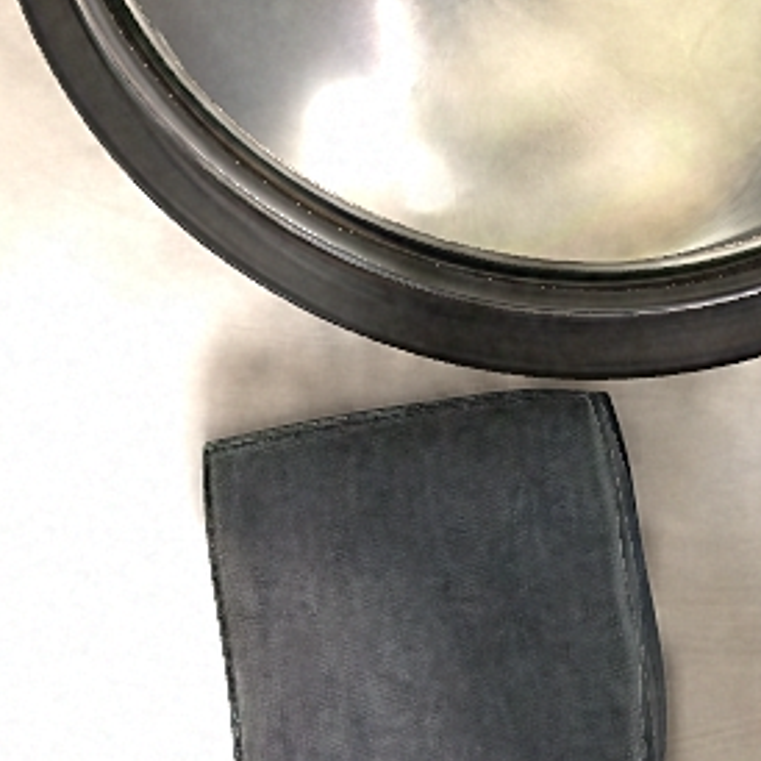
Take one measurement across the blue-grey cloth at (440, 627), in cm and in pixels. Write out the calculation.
Actual size ≈ 14.7 cm
Edge pixels: (222, 659), (652, 596)
Size in pixels = √((652 - 222)² + (659 - 596)²) = 435 px
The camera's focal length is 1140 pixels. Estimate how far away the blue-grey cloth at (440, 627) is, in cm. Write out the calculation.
Distance from the camera = focal length × actual size / size in pixels = 1140 × 14.7 / 435 = 38.5 cm
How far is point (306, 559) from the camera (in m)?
0.382
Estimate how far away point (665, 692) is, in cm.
38.5
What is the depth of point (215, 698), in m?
0.382
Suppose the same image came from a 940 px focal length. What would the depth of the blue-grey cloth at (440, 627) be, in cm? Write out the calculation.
Distance from the camera = focal length × actual size / size in pixels = 940 × 14.7 / 435 = 31.8 cm
